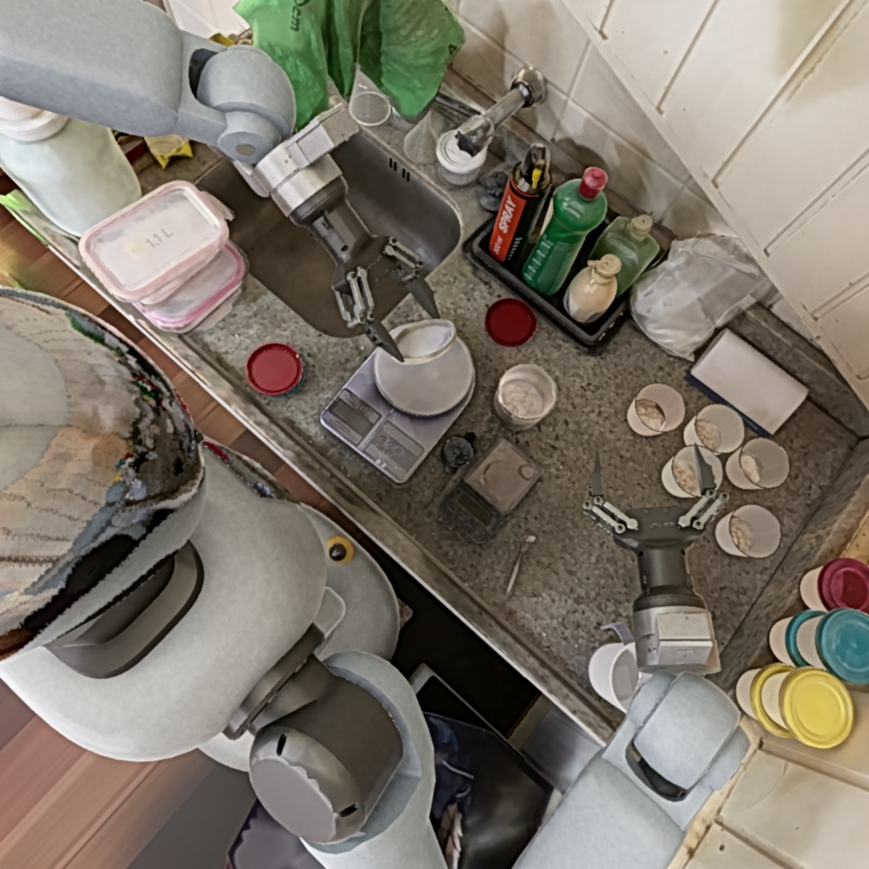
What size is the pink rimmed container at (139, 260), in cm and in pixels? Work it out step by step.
True span ≈ 18.8 cm
Edges: (102, 284), (209, 194)
Span in the image = √((209 − 102)² + (284 − 194)²) = 140 px
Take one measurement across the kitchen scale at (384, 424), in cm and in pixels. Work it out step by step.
True span ≈ 15.7 cm
Edges: (366, 360), (448, 426)
Span in the image = √((448 − 366)² + (426 − 360)²) = 105 px
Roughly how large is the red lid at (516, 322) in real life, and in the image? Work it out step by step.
True span ≈ 8.1 cm
Edges: (484, 322), (536, 322)
Span in the image = 536 − 484 = 52 px
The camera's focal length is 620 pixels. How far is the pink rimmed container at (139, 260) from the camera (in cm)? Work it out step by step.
Depth = focal length × true span ÷ span in the image = 620 × 18.8 ÷ 140 = 83.3 cm
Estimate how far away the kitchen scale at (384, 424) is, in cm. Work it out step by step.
Depth = focal length × true span ÷ span in the image = 620 × 15.7 ÷ 105 = 92.7 cm
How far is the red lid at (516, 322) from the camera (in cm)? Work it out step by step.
Depth = focal length × true span ÷ span in the image = 620 × 8.1 ÷ 52 = 96.6 cm
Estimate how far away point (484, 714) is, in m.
1.640
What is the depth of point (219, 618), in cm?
42.4
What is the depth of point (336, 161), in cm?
119.1
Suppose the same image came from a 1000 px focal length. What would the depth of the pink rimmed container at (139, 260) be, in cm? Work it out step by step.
Depth = focal length × true span ÷ span in the image = 1000 × 18.8 ÷ 140 = 134.3 cm
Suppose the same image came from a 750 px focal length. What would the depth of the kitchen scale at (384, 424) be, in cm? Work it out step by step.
Depth = focal length × true span ÷ span in the image = 750 × 15.7 ÷ 105 = 112.1 cm
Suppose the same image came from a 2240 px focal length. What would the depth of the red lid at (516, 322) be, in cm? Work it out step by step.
Depth = focal length × true span ÷ span in the image = 2240 × 8.1 ÷ 52 = 348.9 cm
